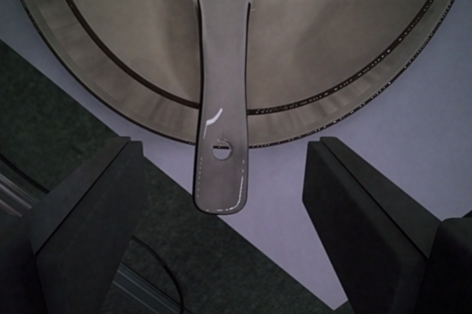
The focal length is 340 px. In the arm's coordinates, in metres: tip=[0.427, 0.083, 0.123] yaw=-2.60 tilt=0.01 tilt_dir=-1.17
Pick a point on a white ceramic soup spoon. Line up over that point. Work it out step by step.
White ceramic soup spoon: at (225, 82)
Where the gripper would land: (222, 107)
Error right in the picture ~ 0.001 m
Error up in the picture ~ 0.021 m
Picture right, in the arm's axes = (cos(yaw), sin(yaw)) = (cos(-2.60), sin(-2.60)) = (-0.857, -0.516)
Picture up, in the arm's axes = (-sin(yaw), cos(yaw)) = (0.516, -0.857)
Move = error right * picture right + error up * picture up = 0.001 * (-0.857, -0.516) + 0.021 * (0.516, -0.857) = (0.010, -0.019) m
Target = tip + move = (0.427, 0.083) + (0.010, -0.019) = (0.437, 0.064) m
Distance to move = sqrt(0.010**2 + (-0.019)**2) = 0.021 m
Lined up already (within 0.02 m)? 0.021 >= 0.02, so no
